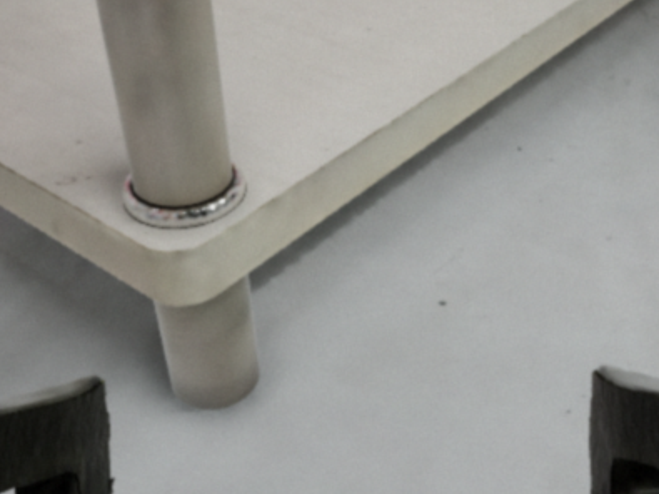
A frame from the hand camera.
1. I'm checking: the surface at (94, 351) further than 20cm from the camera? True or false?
True.
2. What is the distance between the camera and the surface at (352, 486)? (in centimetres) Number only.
22.4
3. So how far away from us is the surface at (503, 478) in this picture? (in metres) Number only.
0.223
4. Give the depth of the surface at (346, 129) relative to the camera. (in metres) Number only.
0.236
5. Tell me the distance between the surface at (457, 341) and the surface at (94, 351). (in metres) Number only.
0.108
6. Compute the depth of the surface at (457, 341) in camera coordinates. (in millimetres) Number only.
263
